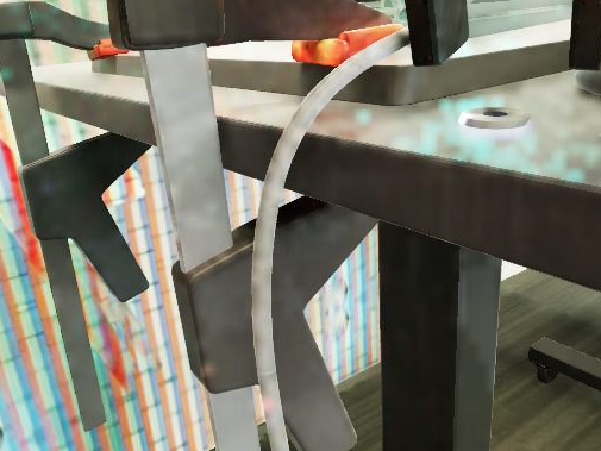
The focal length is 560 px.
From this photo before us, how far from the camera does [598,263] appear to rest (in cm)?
9.6

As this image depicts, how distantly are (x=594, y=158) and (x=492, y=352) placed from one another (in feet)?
1.38

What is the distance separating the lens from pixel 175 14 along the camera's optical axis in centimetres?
16.4

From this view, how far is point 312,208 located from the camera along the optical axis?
21.4 centimetres

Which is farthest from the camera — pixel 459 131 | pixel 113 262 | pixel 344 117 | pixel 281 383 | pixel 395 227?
pixel 395 227

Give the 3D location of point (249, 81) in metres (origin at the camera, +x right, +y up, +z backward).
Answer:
(-0.022, 0.063, -0.244)

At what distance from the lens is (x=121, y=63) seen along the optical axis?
36.1 centimetres

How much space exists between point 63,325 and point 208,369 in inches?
9.36

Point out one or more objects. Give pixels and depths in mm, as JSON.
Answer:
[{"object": "washer", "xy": [509, 119], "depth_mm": 136}]

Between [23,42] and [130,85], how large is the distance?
0.09m

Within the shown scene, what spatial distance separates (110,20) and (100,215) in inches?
9.74

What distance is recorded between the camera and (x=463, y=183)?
113 mm

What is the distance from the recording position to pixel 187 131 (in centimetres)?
17.9

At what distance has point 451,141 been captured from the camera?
0.13 m

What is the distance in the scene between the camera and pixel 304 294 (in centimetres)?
21.8

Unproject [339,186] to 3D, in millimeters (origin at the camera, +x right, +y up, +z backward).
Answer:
(10, 10, -145)

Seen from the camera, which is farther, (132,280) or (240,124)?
(132,280)

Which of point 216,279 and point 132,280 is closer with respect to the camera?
point 216,279
